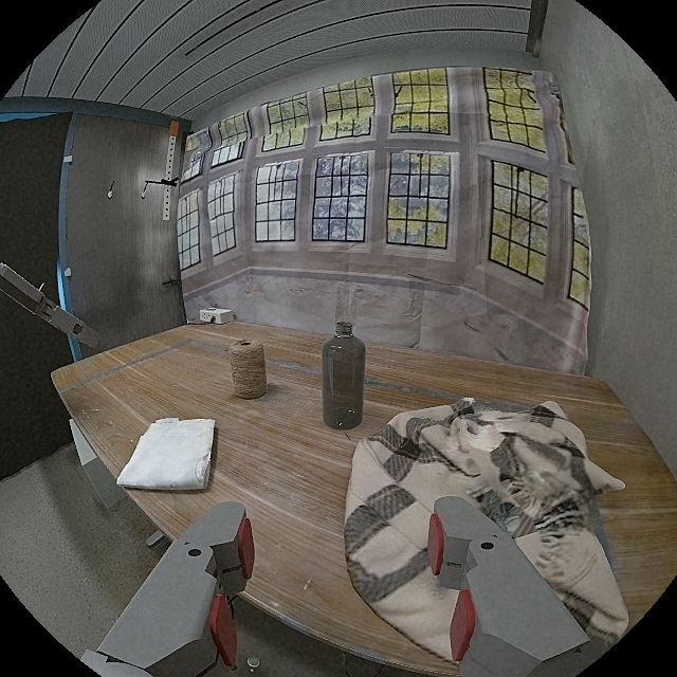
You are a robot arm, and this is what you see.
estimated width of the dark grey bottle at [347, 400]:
6.5 centimetres
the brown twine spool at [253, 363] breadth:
6.6 centimetres
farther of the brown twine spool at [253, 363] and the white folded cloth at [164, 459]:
the brown twine spool
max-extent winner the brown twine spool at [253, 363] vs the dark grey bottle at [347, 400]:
the dark grey bottle
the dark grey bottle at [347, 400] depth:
41.7 centimetres
